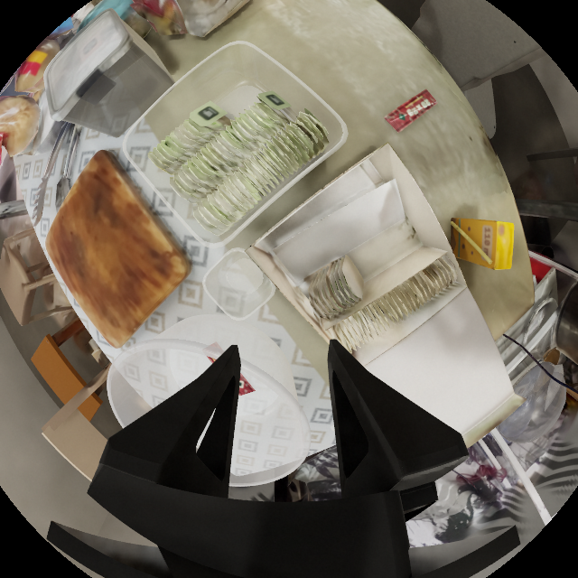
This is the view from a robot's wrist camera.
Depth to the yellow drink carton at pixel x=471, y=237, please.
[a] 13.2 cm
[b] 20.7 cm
b
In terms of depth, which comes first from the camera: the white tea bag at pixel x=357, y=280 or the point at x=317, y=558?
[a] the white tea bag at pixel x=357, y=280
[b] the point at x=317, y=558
b
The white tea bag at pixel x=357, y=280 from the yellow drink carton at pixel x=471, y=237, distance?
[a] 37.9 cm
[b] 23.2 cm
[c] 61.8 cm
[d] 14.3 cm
d
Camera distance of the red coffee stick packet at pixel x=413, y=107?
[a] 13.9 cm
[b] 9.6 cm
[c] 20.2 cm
c
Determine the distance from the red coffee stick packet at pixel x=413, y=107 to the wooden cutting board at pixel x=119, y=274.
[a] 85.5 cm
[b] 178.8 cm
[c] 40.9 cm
c
